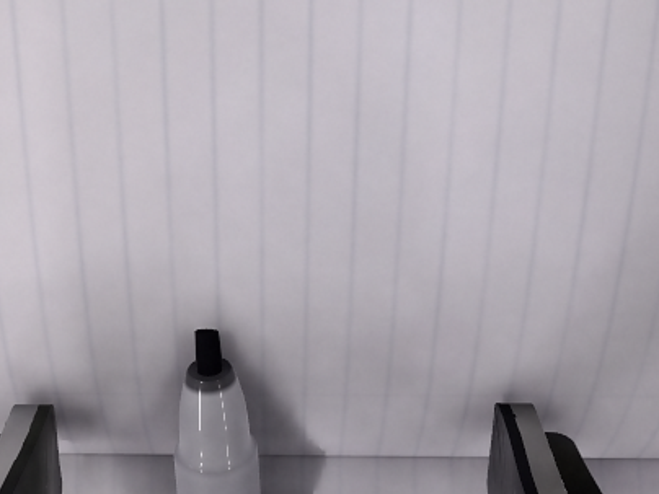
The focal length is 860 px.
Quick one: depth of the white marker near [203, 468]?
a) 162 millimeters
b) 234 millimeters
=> a
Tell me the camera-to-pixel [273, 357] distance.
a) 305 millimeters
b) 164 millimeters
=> b
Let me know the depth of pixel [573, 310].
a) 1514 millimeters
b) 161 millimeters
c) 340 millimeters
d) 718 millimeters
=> b
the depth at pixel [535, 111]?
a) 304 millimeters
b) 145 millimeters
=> b
